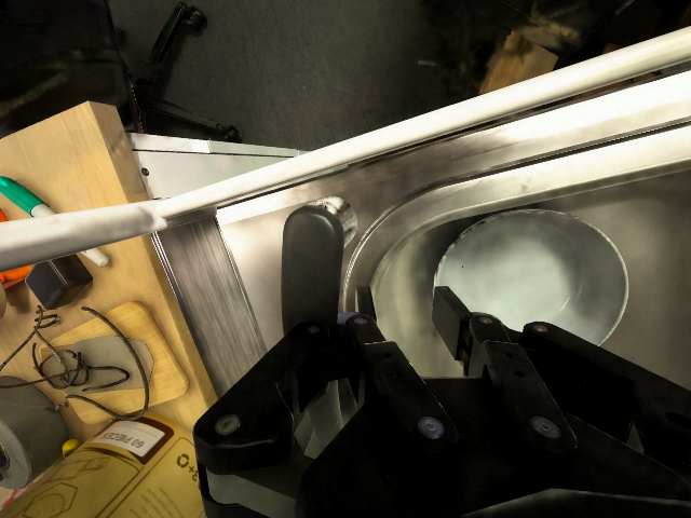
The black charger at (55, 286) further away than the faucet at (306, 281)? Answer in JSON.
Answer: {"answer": true}
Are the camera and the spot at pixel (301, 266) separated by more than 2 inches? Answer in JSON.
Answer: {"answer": true}
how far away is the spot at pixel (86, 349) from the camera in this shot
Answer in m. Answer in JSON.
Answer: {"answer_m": 0.352}
